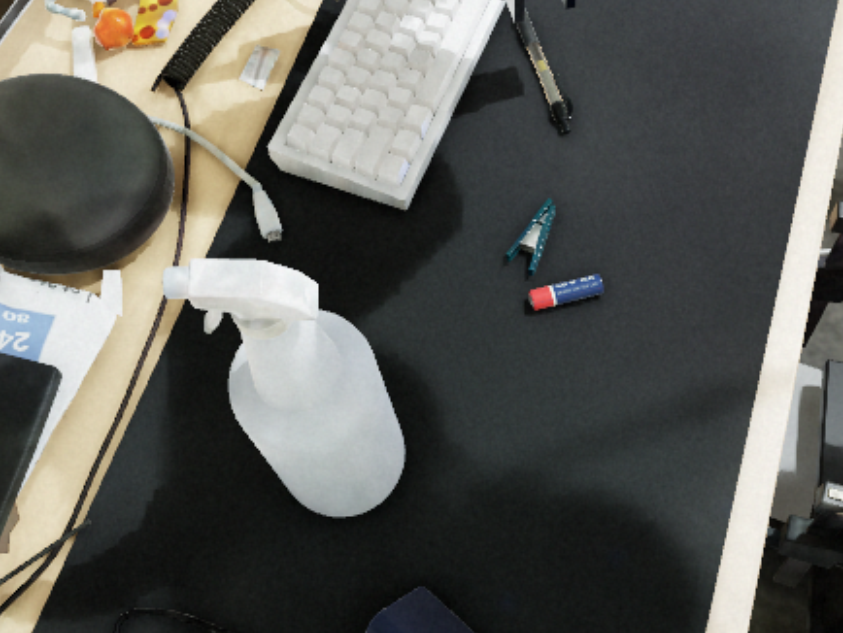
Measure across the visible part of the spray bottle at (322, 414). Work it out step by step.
Physical size ~ 8.2 cm
Opposite edges: (252, 440), (386, 392)
Size in the image = sqrt((386 - 252)**2 + (440 - 392)**2) = 142 px
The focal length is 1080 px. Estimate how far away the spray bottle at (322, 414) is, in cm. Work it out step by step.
Depth = focal length * physical size / size in the image = 1080 * 8.2 / 142 = 62.4 cm
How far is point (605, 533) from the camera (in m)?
0.69
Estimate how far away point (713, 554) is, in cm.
66.8
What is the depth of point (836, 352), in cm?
145.5
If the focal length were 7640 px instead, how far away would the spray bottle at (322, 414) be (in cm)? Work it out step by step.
Depth = focal length * physical size / size in the image = 7640 * 8.2 / 142 = 441.2 cm
